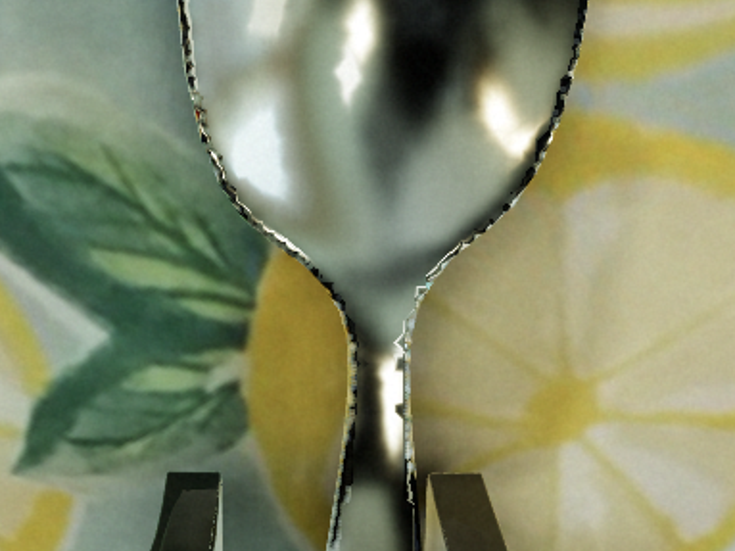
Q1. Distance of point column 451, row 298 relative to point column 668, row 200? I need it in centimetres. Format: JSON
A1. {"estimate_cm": 3}

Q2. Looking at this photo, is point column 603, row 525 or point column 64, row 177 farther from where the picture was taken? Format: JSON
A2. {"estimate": "point column 603, row 525"}

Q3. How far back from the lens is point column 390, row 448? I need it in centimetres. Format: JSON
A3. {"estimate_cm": 15}

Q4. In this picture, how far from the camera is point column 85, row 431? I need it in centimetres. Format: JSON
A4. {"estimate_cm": 16}

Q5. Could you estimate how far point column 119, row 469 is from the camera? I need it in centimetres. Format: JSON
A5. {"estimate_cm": 17}

